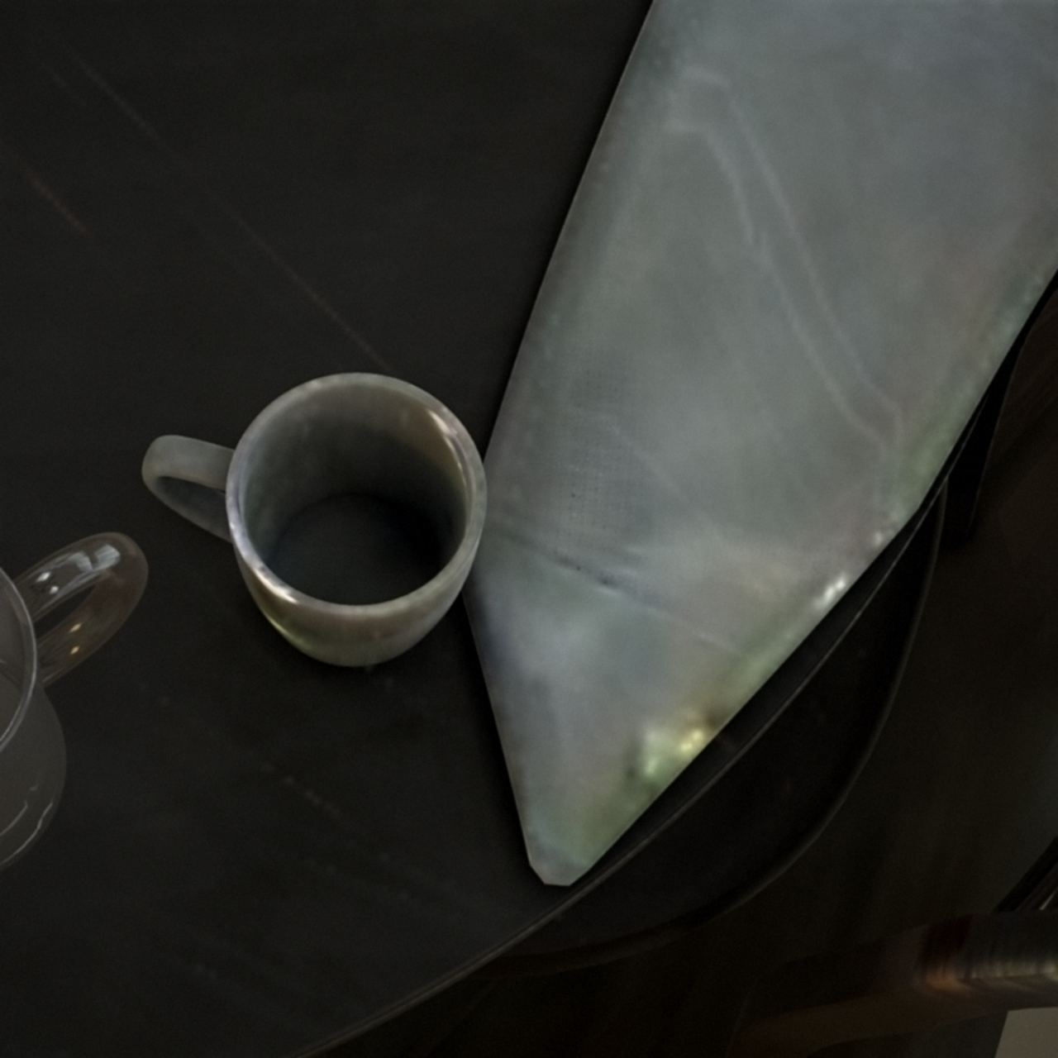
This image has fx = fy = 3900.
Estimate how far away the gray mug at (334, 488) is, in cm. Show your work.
Real size ≈ 9.6 cm
Edge pixels: (263, 410), (446, 611)
Size in the image = sqrt((446 - 263)^2 + (611 - 410)^2) = 272 px
Depth = focal length * real size / size in the image = 3900 * 9.6 / 272 = 137.6 cm
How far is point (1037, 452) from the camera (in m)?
2.258
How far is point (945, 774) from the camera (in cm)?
219.8
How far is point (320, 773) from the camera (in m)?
1.437
